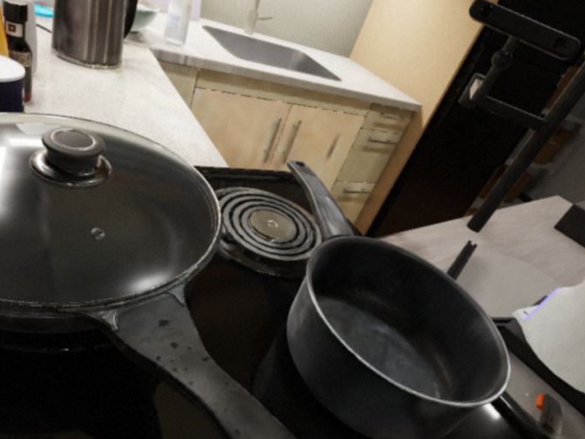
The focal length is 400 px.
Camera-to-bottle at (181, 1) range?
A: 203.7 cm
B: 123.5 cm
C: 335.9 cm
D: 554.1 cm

B: 123.5 cm

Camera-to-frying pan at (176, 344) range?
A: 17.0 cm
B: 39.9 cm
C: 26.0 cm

C: 26.0 cm

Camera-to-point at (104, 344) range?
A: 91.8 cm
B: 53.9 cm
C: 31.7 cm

C: 31.7 cm

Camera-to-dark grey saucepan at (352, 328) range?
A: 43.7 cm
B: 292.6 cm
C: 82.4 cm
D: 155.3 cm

A: 43.7 cm

